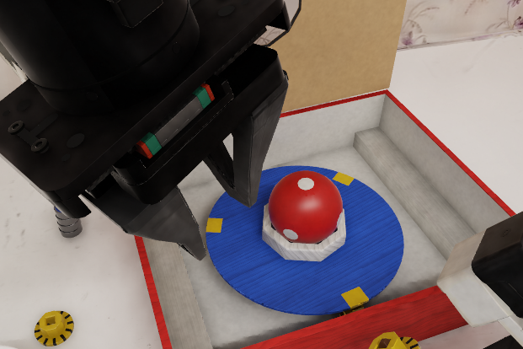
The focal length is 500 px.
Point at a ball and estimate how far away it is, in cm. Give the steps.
Position in the image: (296, 218)
Endpoints: (268, 206), (342, 206)
Span in pixels = 342 − 268 = 74 px
True span ≈ 6.2 cm
Depth = focal length × true span ÷ span in pixels = 500 × 6.2 ÷ 74 = 41.9 cm
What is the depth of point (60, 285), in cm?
46.0
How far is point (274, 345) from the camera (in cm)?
33.5
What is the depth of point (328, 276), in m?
0.417
